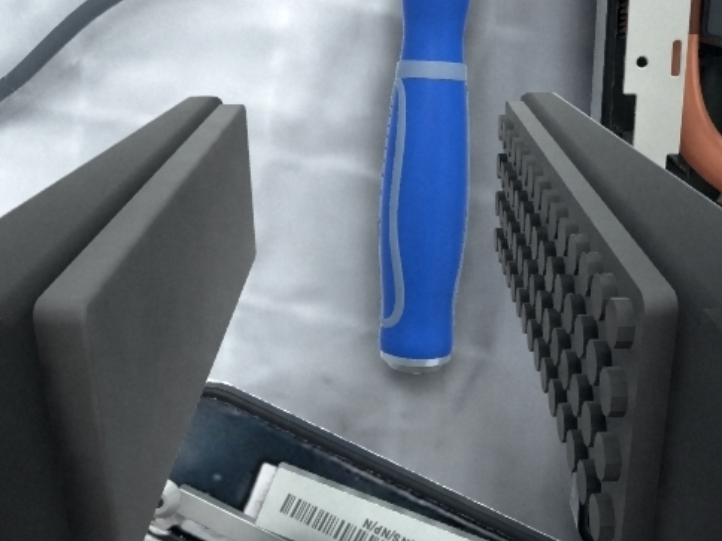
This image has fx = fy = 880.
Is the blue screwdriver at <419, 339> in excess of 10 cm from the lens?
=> Yes
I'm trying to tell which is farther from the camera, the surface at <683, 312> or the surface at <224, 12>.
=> The surface at <224, 12>
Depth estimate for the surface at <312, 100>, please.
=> 22.5 cm
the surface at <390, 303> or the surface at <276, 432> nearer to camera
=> The surface at <276, 432>
